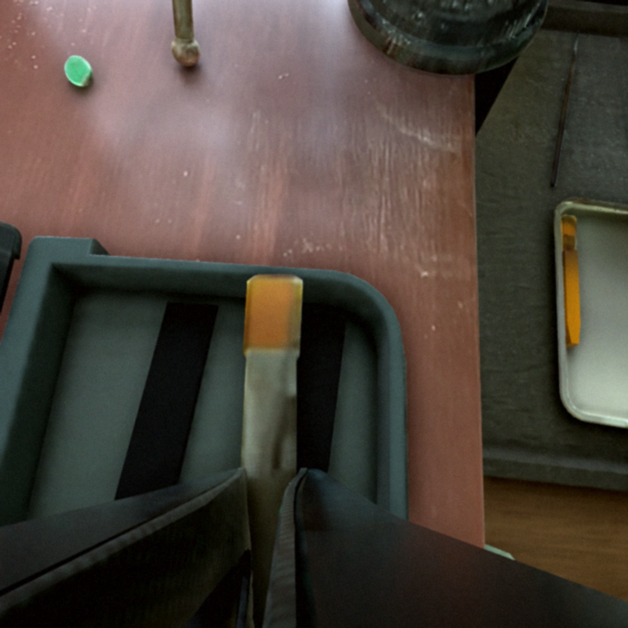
How far back from the lens is the thin brown file at (552, 181)? around 327 millimetres
Is the utility knife at (569, 239) farther from the camera than pixel (201, 178)? Reply YES or NO. YES
Which is the closer of the two, pixel (444, 102) or pixel (536, 357)? pixel (444, 102)
How far into the scene is pixel (388, 615), counting from the camera? around 17 millimetres
Is it pixel (380, 405) or pixel (235, 86) that's closer to the camera? pixel (380, 405)
Between pixel (388, 615) and pixel (201, 178), what's the distance? around 129 millimetres
Depth estimate for pixel (377, 90), please. around 144 millimetres
